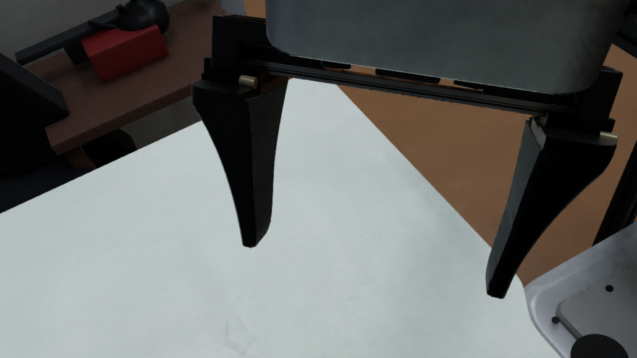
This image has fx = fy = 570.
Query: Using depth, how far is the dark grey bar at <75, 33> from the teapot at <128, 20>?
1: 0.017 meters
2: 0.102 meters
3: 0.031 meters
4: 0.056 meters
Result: 2: 0.102 meters
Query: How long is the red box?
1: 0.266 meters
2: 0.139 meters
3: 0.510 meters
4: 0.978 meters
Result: 2: 0.139 meters
